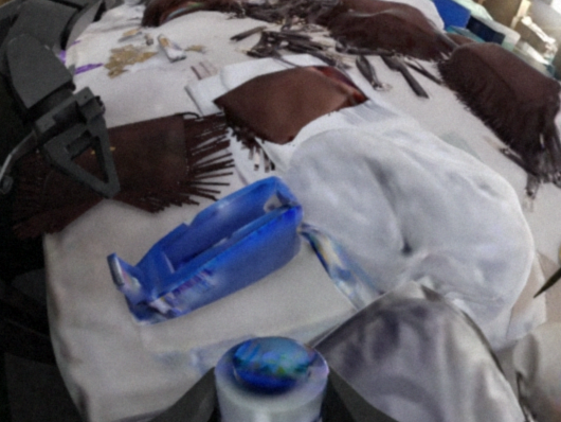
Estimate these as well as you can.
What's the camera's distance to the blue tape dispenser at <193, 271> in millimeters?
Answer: 281 mm
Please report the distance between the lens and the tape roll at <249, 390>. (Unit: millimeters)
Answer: 78 mm
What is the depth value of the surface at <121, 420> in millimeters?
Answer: 195 mm
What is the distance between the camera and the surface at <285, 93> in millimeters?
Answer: 505 mm
